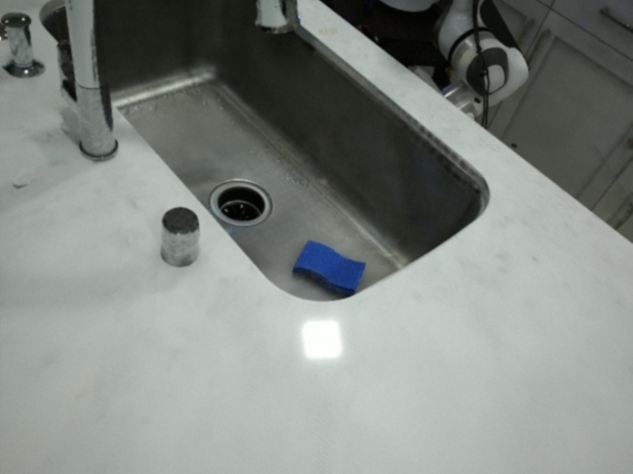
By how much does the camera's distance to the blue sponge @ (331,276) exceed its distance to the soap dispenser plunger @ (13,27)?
0.20 m
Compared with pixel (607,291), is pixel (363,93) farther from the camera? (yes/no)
yes
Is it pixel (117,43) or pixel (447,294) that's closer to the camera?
pixel (447,294)
